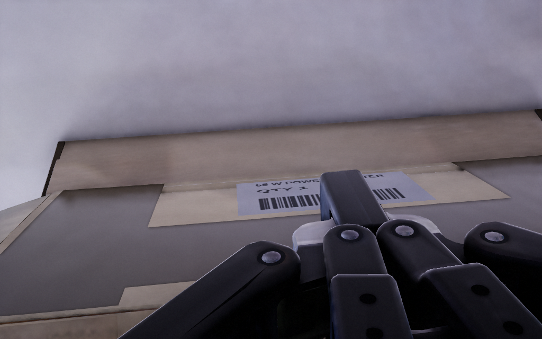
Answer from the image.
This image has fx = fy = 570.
How far in front of the tool tip does point (458, 135) sit along the tool axis, ignoring sideways offset? In m, please. 0.113 m.
Tell me which way, left or right, the TCP should go for point (200, 237). Left.
side-to-side offset of point (191, 56) from fingertips
In m, please. 0.047 m to the left.
Which direction, left or right, aligns the end effector with point (458, 135)? Right.
